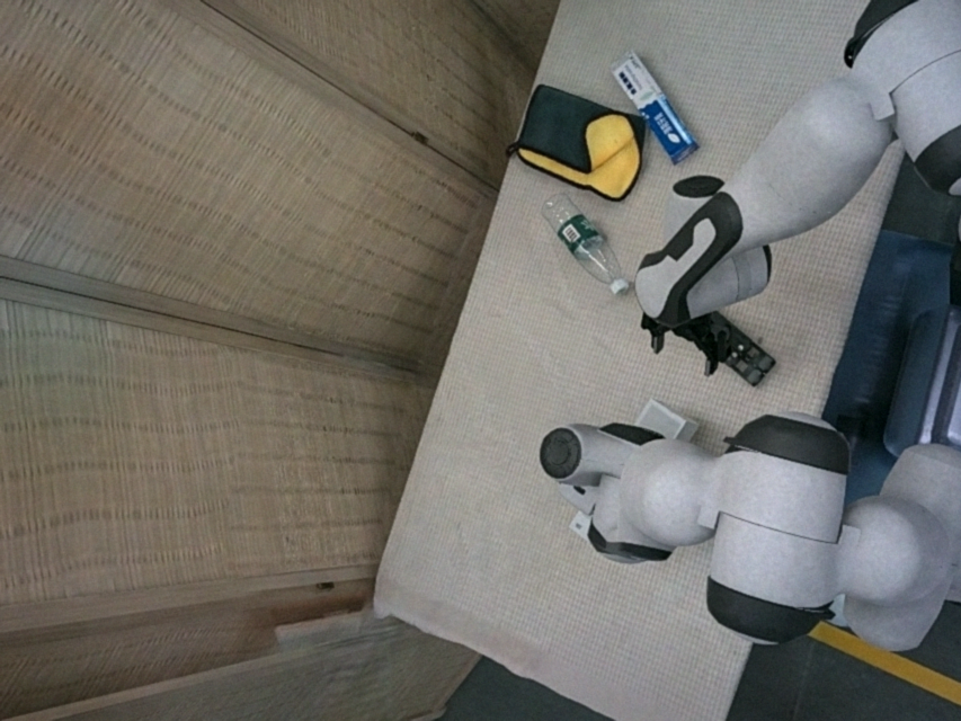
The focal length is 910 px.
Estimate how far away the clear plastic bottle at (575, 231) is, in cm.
175.2
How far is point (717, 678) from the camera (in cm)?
151.2
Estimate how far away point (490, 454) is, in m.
1.727
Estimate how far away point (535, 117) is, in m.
1.761
